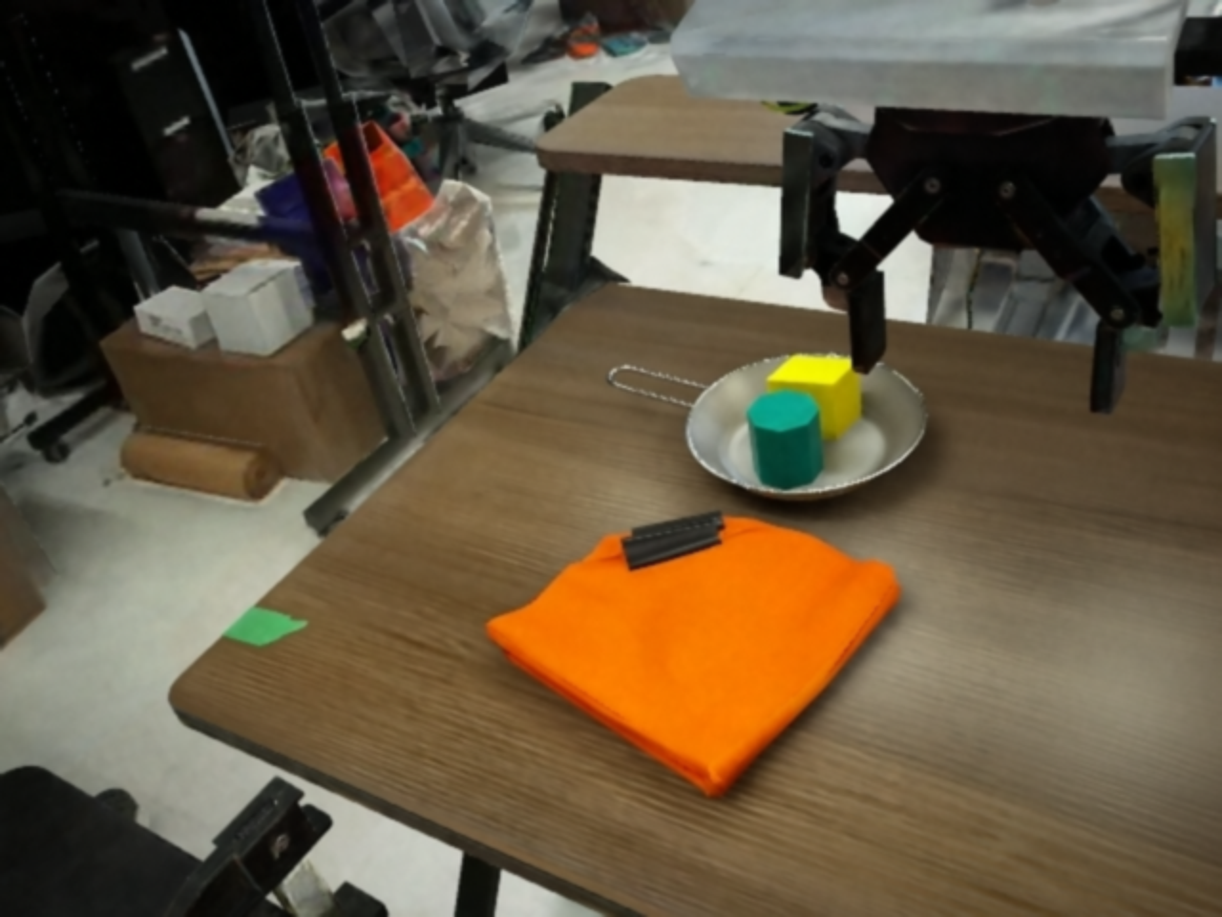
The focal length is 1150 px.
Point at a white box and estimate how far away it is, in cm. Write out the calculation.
Pixel: (258, 321)
Edge pixels: (239, 265), (273, 351)
Apparent size = √((273 - 239)² + (351 - 265)²) = 92 px
True size ≈ 16.0 cm
Depth = focal length · true size / apparent size = 1150 · 16.0 / 92 = 200.0 cm
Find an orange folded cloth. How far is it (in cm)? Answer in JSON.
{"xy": [617, 621], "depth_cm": 56.3}
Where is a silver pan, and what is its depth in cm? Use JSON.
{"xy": [722, 425], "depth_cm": 69.2}
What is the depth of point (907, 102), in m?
0.304
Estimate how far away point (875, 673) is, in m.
0.530
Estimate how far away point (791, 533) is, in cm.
59.2
